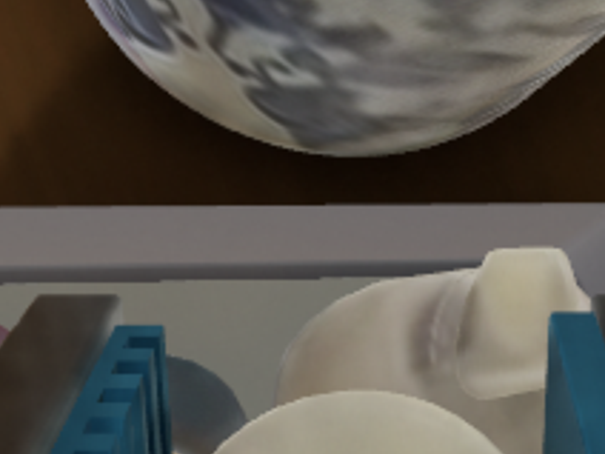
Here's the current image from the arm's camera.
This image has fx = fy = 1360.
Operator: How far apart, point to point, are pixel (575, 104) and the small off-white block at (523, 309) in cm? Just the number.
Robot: 4.0
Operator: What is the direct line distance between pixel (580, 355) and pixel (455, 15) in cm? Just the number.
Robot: 3.9
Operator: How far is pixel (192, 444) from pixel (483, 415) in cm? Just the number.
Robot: 3.4
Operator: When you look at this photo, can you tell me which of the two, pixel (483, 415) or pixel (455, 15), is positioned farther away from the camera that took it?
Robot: pixel (483, 415)
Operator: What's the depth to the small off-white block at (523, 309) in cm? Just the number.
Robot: 15.5
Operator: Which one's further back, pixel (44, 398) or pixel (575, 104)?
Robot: pixel (575, 104)
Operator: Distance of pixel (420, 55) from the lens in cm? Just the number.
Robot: 12.5
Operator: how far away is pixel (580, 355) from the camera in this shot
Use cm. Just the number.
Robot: 8.4
